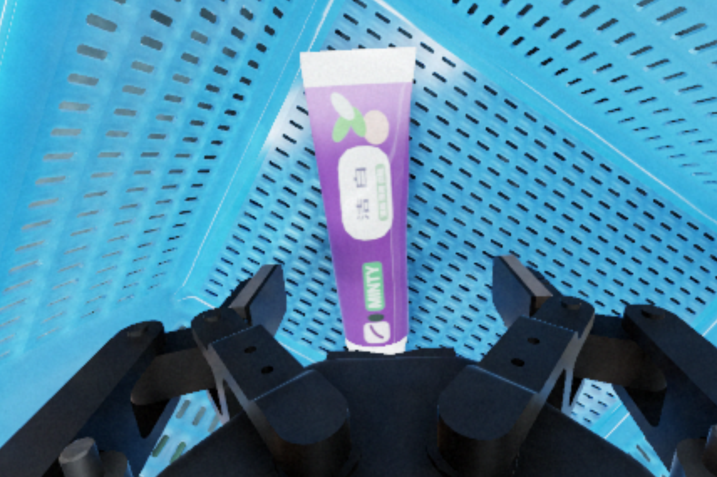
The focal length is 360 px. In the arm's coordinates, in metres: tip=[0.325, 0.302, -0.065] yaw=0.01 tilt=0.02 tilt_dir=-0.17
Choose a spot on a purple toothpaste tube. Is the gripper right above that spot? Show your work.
Purple toothpaste tube: pixel (371, 276)
Spot straight below the gripper: (386, 259)
Gap right in the image ≈ -0.007 m
Gap up in the image ≈ -0.007 m
Image right, in the arm's axes = (cos(yaw), sin(yaw)) = (cos(0.01), sin(0.01)) = (1.000, 0.010)
Image up, in the arm's axes = (-sin(yaw), cos(yaw)) = (-0.010, 1.000)
Move = gap right × image right + gap up × image up = -0.007 × (1.000, 0.010) + (-0.007) × (-0.010, 1.000) = (-0.007, -0.007) m
New position = tip + move = (0.325, 0.302) + (-0.007, -0.007) = (0.318, 0.295) m
Distance to move = √((-0.007)² + (-0.007)²) = 0.010 m
Lined up (within 0.02 m)? 0.010 < 0.02, so yes
